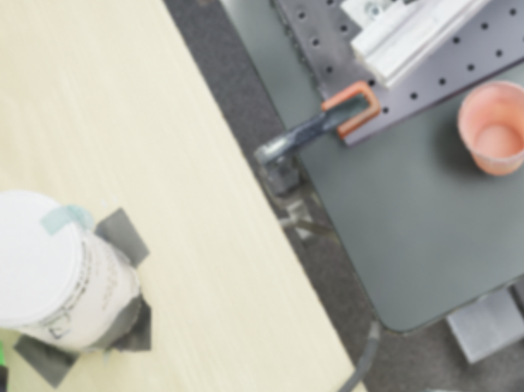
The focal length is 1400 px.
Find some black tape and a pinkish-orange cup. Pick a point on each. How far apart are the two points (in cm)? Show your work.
Black tape: at (38, 351), depth ~ 110.1 cm
Pinkish-orange cup: at (509, 128), depth ~ 112.2 cm
Offset in the image plane ~ 41.1 cm
Depth offset = 112.2 - 110.1 = 2.1 cm
Distance = sqrt(offset in the image plane**2 + depth offset**2) = sqrt(41.1**2 + 2.1**2) = 41.2 cm
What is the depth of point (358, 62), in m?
1.126
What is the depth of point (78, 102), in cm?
113.0
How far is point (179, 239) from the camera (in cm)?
111.1
